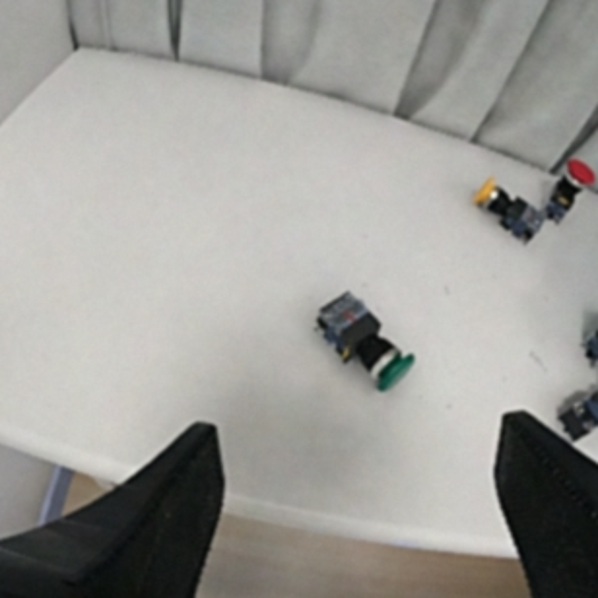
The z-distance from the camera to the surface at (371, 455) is 35 centimeters.
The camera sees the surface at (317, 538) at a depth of 98 centimeters.
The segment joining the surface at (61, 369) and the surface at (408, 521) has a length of 27 centimeters.
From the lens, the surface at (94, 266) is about 40 centimeters away.
